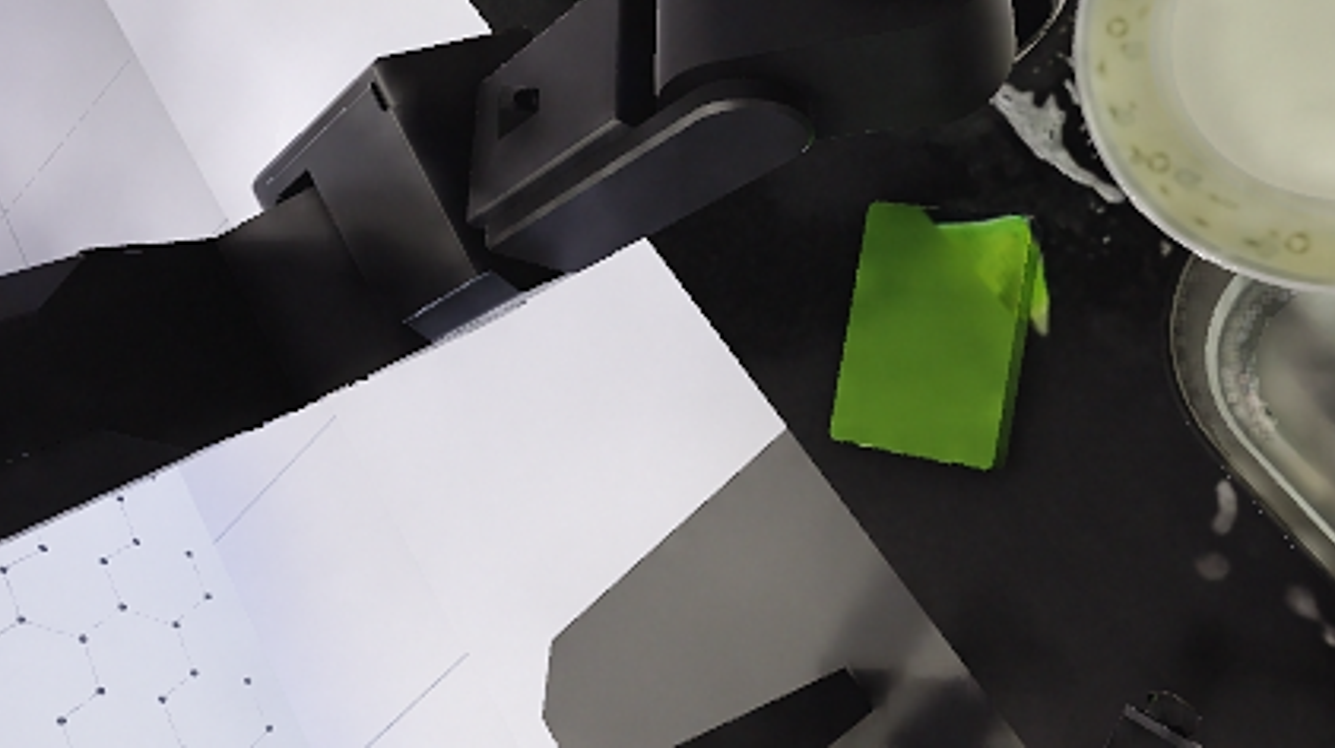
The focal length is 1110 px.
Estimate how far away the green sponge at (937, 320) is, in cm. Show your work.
Physical size ≈ 11.1 cm
Endpoints: (916, 456), (956, 209)
Size in the image = √((956 − 916)² + (456 − 209)²) = 250 px
Depth = focal length × physical size / size in the image = 1110 × 11.1 / 250 = 49.3 cm
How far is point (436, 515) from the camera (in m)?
1.674
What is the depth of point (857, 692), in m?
1.111
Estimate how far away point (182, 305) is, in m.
0.448
